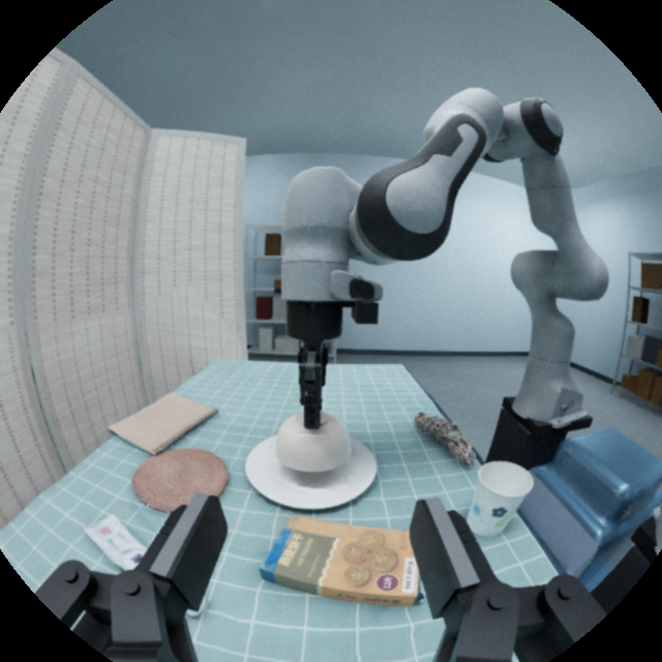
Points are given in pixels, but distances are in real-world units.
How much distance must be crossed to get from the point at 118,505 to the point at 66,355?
52.2 centimetres

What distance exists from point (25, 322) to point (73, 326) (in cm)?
18.3

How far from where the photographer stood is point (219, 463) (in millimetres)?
374

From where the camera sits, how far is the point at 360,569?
192 mm

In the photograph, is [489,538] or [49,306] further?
[49,306]

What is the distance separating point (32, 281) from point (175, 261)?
1.912ft

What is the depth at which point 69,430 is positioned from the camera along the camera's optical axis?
46.4 centimetres

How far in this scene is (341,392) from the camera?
71.9cm

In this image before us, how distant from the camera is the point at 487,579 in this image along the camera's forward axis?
0.131 feet

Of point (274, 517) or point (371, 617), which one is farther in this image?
point (274, 517)

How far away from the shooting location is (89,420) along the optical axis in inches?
21.90

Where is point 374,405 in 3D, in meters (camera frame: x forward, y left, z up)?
(0.639, -0.106, -0.181)

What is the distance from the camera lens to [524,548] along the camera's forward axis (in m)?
0.194

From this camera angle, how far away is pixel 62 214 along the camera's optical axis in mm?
423

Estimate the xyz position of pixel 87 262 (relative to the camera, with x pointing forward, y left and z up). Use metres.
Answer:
(0.560, 0.717, 0.203)

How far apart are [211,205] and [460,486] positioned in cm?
118.7

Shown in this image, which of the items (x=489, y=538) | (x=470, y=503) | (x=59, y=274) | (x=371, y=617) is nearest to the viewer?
(x=371, y=617)
